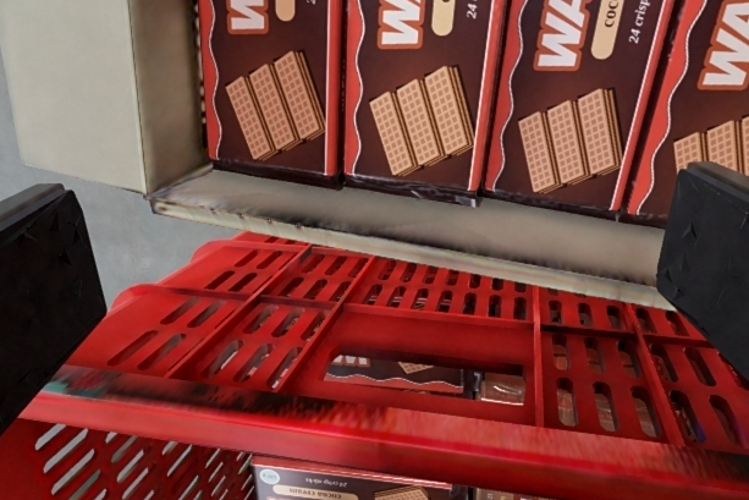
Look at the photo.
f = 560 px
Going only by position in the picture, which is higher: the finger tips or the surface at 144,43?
The surface at 144,43 is higher in the picture.

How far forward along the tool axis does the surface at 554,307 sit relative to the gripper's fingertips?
About 18.9 cm along the axis.

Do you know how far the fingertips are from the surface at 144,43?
I'd put it at 25.8 cm.

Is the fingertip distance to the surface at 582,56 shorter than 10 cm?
No

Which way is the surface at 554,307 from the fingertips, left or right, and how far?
For the surface at 554,307: 9.9 cm to the right.

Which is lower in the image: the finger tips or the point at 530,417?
In the image, the point at 530,417 appears lower than the finger tips.

